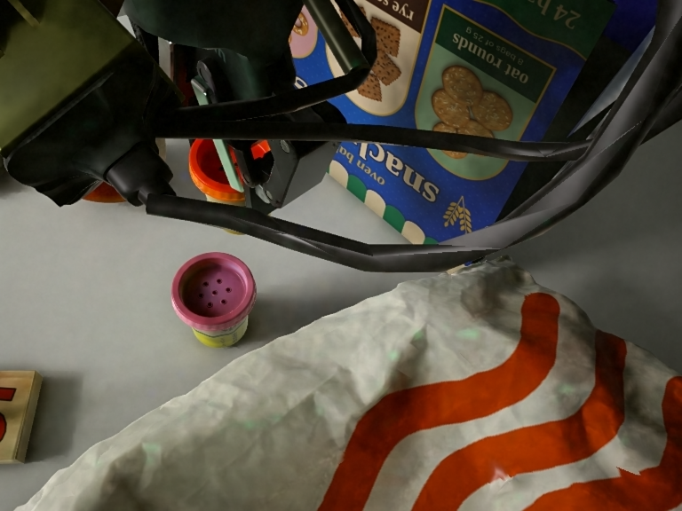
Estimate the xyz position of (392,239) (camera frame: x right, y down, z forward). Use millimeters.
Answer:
(40, -12, 442)

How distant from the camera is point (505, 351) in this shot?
0.302 metres

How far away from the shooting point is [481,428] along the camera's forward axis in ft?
0.977

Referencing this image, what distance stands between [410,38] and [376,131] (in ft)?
0.667

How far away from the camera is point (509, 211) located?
466 millimetres

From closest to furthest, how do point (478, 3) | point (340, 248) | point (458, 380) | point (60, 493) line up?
point (340, 248), point (60, 493), point (478, 3), point (458, 380)

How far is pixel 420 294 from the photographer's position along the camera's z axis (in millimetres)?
322

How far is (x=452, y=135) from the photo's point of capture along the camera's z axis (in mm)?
141

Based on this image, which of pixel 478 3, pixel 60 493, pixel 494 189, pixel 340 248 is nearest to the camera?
pixel 340 248

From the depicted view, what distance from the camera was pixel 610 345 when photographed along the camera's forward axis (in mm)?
333

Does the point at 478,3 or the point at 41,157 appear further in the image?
the point at 478,3

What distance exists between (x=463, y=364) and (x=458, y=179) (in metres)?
0.125

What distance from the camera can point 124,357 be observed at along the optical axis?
0.373 meters

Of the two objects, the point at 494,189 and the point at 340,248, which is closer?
the point at 340,248

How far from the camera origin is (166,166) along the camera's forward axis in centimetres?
12.5

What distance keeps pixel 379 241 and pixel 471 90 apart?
0.508ft

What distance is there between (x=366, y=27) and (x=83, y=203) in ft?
1.109

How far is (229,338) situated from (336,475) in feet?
0.408

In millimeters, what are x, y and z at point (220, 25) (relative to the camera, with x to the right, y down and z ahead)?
(-42, -80, 196)

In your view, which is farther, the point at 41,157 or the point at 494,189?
the point at 494,189

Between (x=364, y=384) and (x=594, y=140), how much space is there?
0.235 meters

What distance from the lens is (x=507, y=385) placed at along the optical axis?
0.978ft

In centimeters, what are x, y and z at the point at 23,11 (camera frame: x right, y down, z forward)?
(-6.8, -5.3, 12.2)
